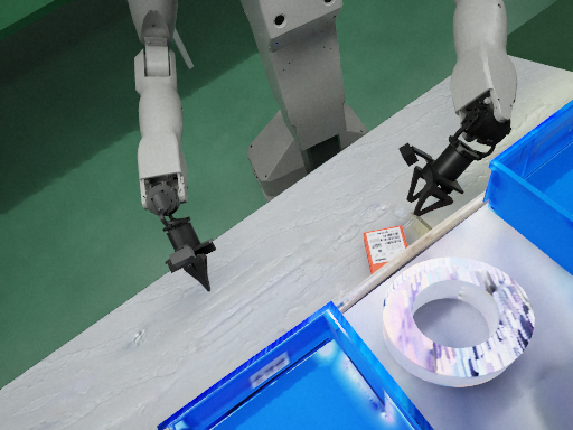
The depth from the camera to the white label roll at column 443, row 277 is 0.484 metres.
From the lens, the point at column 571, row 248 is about 0.479 metres away.
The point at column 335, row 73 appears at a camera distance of 1.184 metres.
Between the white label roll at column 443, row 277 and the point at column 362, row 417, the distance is 0.182 metres.
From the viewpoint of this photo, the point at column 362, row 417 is 0.479 metres away.
